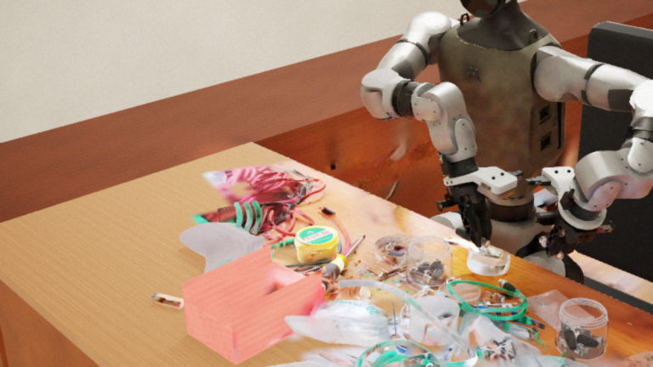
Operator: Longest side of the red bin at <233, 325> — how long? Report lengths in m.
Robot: Approx. 0.21 m.
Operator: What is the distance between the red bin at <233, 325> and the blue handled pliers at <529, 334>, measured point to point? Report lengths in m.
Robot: Approx. 0.42 m.
